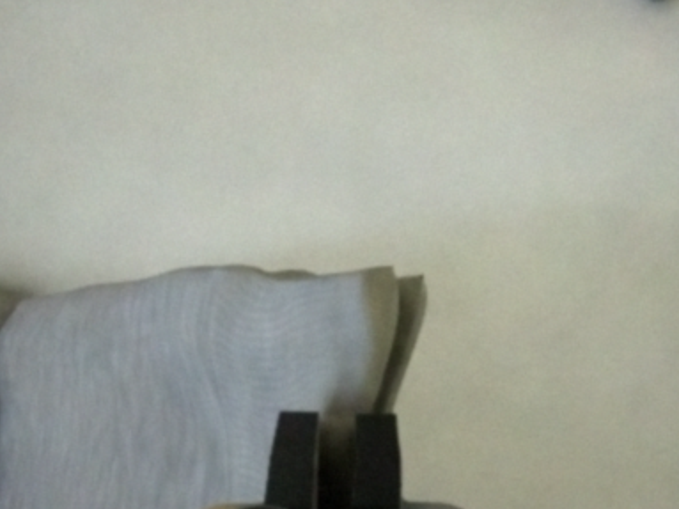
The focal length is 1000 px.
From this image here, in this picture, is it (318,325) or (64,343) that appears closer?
(318,325)

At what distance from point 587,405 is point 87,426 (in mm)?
213

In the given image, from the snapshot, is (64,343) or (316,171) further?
(316,171)

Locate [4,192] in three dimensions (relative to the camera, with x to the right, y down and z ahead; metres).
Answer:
(-0.145, -0.027, 0.434)

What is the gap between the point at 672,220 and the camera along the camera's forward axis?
445 millimetres

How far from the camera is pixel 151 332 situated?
287 mm

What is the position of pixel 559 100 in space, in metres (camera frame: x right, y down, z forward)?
(0.102, -0.072, 0.458)

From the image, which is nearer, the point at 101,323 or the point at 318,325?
the point at 318,325

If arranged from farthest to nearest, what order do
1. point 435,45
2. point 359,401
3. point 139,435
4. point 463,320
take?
point 435,45 → point 463,320 → point 139,435 → point 359,401

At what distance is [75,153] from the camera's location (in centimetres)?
44.0

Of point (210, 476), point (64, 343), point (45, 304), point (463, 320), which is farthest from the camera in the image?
point (463, 320)

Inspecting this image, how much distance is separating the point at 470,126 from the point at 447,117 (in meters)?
0.011

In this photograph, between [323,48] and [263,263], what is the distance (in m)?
0.106

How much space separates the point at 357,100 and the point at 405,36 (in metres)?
0.040

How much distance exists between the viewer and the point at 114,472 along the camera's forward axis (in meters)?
0.292

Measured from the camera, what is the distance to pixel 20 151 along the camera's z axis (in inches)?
17.28

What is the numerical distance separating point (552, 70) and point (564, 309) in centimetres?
11.4

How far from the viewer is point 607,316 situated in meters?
0.432

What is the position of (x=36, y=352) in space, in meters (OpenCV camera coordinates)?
(-0.109, 0.035, 0.362)

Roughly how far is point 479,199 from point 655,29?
124 mm

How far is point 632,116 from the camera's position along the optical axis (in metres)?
0.458

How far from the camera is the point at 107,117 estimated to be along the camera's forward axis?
1.459 ft

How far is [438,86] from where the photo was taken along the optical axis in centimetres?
45.7
